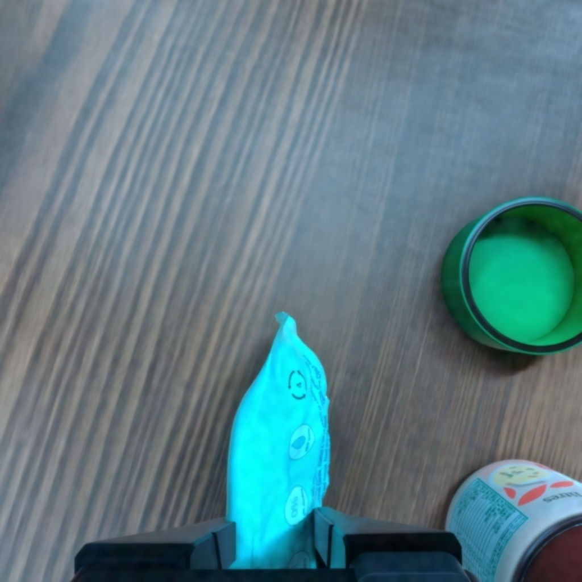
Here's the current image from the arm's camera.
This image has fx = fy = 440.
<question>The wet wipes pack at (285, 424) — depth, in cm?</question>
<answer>12.1 cm.</answer>
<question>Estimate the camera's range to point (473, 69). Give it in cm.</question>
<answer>21.9 cm.</answer>
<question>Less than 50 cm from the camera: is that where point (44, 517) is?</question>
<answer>Yes.</answer>
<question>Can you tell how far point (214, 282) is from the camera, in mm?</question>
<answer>210 mm.</answer>
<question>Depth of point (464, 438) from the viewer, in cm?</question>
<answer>20.8 cm.</answer>
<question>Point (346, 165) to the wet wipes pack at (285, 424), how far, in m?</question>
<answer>0.138 m.</answer>
